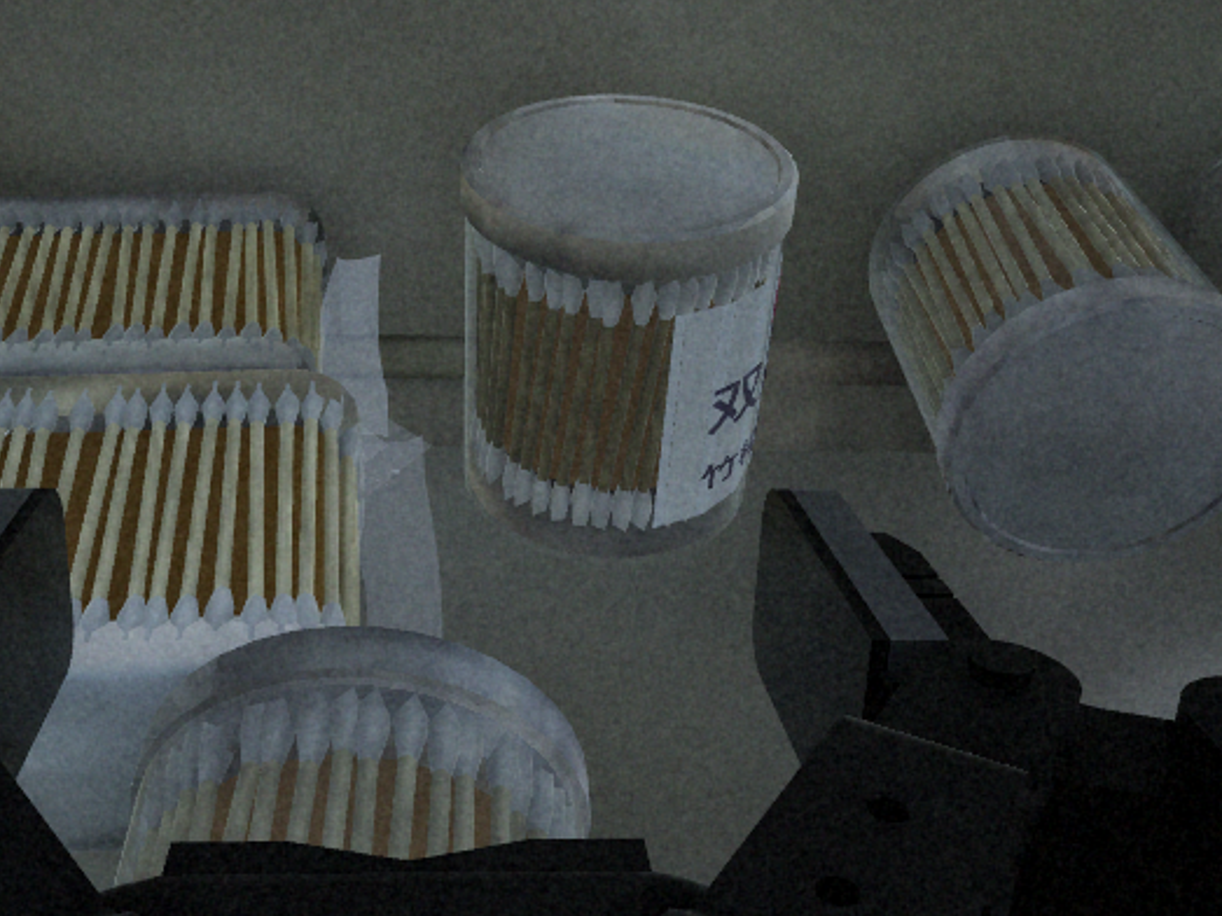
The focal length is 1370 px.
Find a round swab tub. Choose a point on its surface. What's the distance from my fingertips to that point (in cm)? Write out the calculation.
Where the fingertips would meet: at (416, 557), depth ≈ 15.5 cm
Round swab tub: at (634, 403), depth ≈ 23.9 cm
Forward = object depth − fingertip depth = 23.9 − 15.5 = 8.4 cm
Right of the fingertips ≈ 3.4 cm
Down from the fingertips ≈ -1.9 cm
Straight-line distance = √(forward² + right² + down²) = √(8.4² + 3.4² + (-1.9)²) = 9.3 cm
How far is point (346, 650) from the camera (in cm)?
16.3
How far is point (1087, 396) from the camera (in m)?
0.243
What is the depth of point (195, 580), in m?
0.204
